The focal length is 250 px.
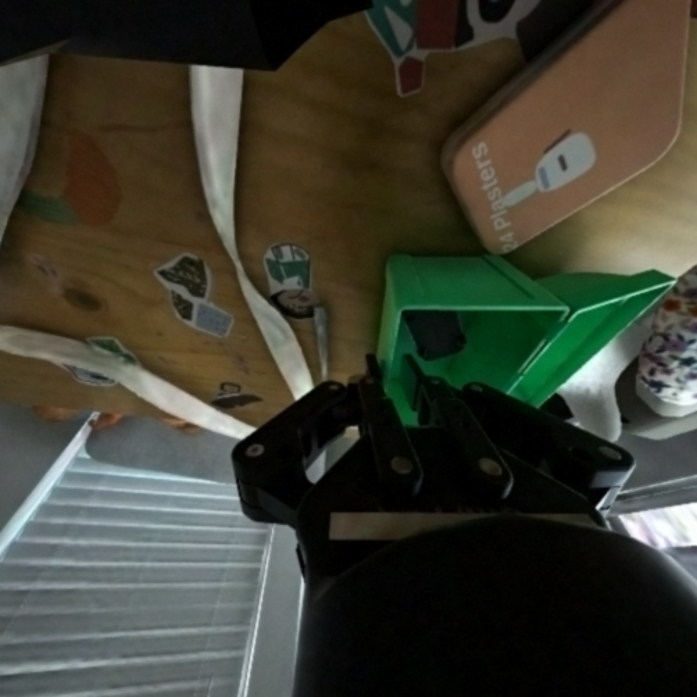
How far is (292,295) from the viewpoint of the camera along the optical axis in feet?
0.57

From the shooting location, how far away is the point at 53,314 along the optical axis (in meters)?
0.19

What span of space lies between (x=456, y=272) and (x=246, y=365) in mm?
193

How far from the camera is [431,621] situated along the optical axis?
0.03 meters

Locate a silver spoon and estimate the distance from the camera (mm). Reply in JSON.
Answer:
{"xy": [321, 307], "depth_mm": 173}

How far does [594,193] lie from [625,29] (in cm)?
5.0

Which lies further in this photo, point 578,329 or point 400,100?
point 578,329

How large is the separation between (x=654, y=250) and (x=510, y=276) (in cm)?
10.9

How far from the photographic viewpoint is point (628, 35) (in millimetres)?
77

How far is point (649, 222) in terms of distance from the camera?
140 mm

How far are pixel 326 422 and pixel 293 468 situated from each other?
4.5 cm

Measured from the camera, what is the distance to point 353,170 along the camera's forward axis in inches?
4.80

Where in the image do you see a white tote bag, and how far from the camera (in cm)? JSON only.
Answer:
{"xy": [217, 102], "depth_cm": 9.4}

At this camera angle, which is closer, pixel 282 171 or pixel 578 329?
pixel 282 171

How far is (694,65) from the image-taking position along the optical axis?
9.8cm

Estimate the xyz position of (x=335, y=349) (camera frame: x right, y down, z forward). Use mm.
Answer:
(-12, 1, 216)

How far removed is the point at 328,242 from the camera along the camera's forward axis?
0.15m

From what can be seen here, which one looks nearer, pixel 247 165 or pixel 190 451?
pixel 247 165

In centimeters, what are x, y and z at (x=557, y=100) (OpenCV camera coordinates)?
(7.4, -8.8, 8.8)
